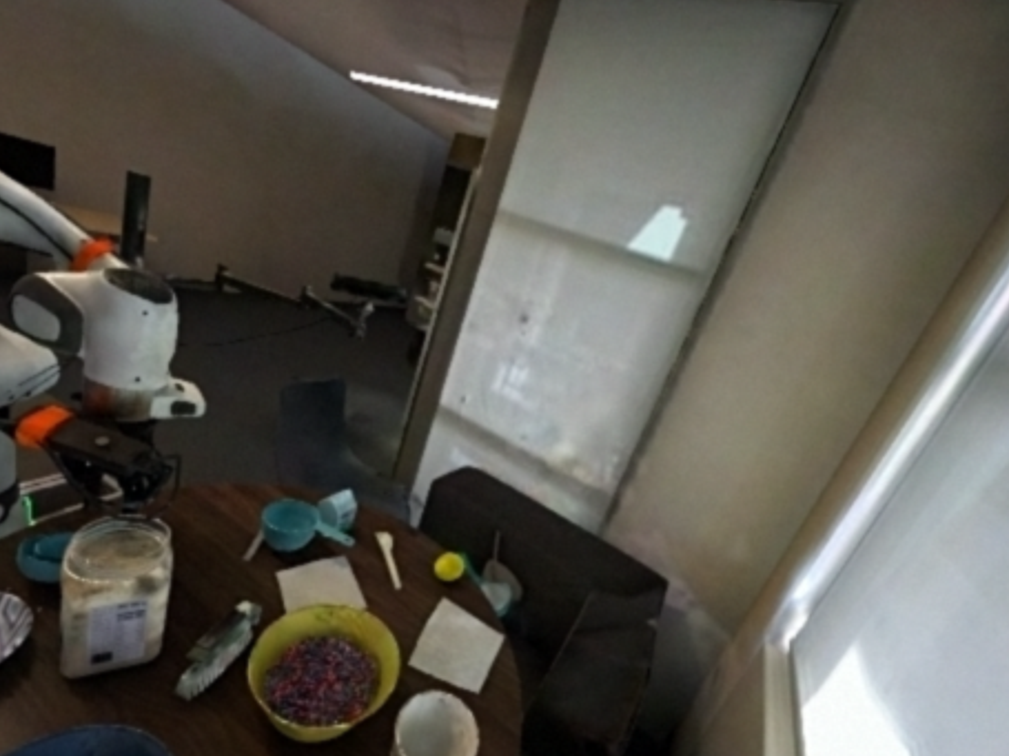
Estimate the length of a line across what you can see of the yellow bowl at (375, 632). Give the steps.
Actual span ≈ 17.4 cm
Edge pixels: (262, 708), (385, 626)
Apparent span = √((385 - 262)² + (708 - 626)²) = 148 px
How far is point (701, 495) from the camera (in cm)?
175.7
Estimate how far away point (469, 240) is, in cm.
210.2
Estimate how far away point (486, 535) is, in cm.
180.9
